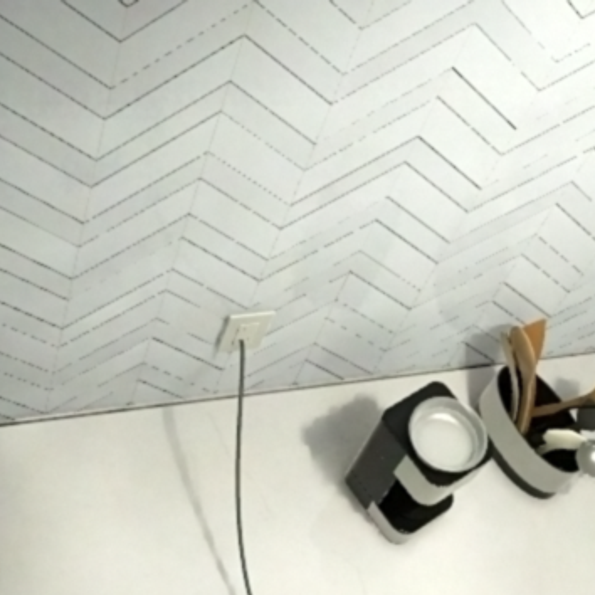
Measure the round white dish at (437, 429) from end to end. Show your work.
Physical span ≈ 12.1 cm
Edge pixels: (410, 434), (487, 434)
Apparent span = 487 − 410 = 77 px
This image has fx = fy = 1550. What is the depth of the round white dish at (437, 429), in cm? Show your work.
Distance = focal length × physical span / apparent span = 1550 × 12.1 / 77 = 243.6 cm
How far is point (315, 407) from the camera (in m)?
2.75
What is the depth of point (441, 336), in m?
2.72
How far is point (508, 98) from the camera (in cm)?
207.4
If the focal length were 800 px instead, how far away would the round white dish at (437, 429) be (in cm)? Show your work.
Distance = focal length × physical span / apparent span = 800 × 12.1 / 77 = 125.7 cm
